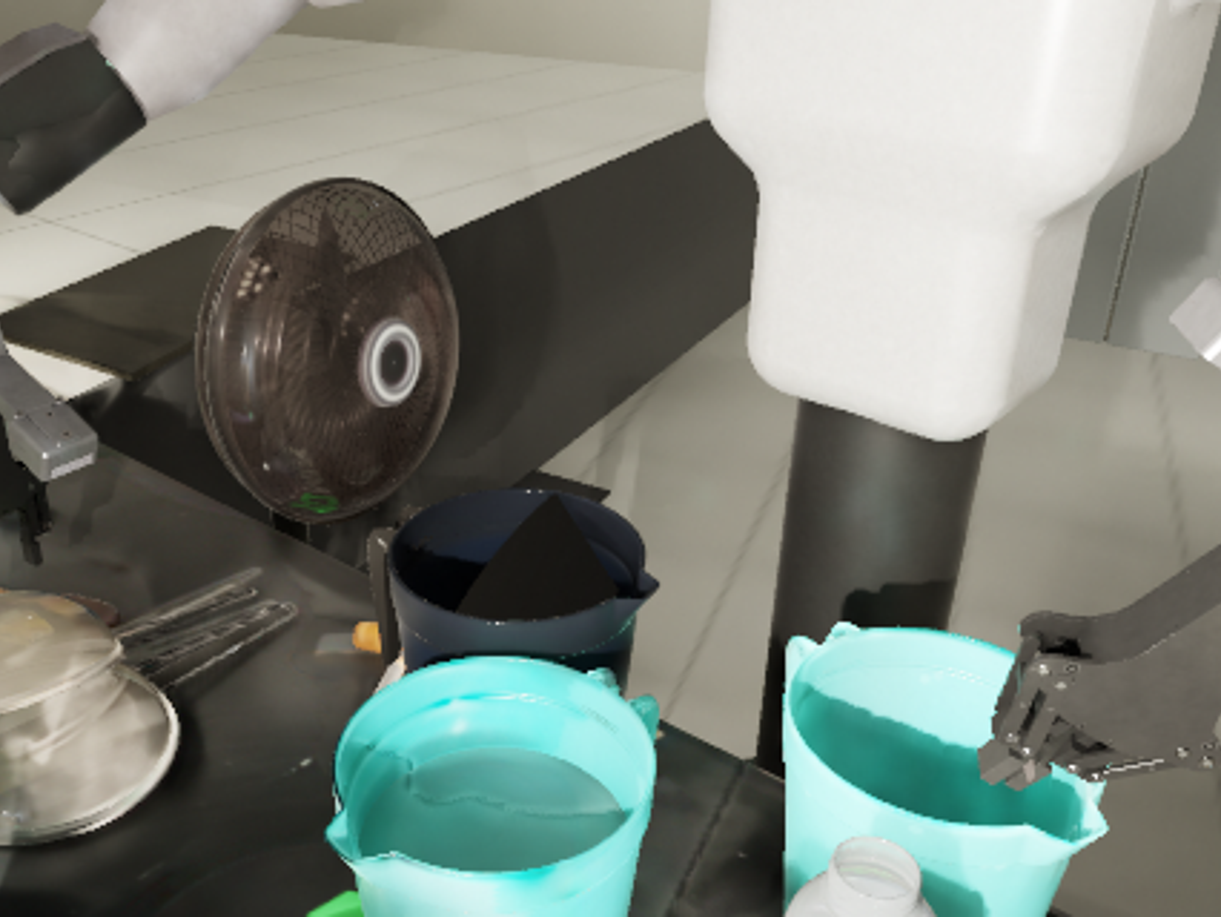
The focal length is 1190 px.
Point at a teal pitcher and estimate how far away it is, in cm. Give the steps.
Pixel: (445, 821)
Edge pixels: (333, 786), (653, 786)
Size in the image = 653 - 333 = 320 px
True size ≈ 15.6 cm
Depth = focal length · true size / size in the image = 1190 · 15.6 / 320 = 58.0 cm
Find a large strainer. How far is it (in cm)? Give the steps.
Pixel: (81, 740)
Edge pixels: (80, 685), (126, 811)
Size in the image = √((126 - 80)² + (811 - 685)²) = 134 px
True size ≈ 9.3 cm
Depth = focal length · true size / size in the image = 1190 · 9.3 / 134 = 82.6 cm
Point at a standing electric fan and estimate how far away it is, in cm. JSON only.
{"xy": [319, 376], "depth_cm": 104.8}
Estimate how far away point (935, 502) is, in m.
0.798
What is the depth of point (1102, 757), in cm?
47.6
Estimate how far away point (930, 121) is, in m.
0.646
